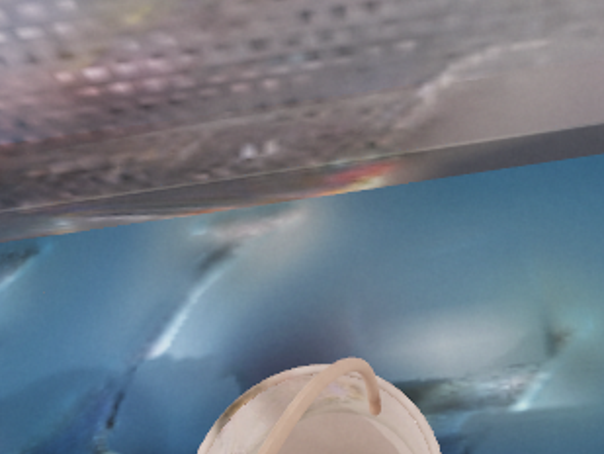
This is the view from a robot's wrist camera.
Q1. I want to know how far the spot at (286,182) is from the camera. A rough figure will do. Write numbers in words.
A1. thirty centimetres

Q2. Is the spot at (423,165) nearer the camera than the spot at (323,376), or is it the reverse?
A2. the spot at (323,376)

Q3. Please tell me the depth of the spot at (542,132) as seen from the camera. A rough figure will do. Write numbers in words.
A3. twenty-eight centimetres

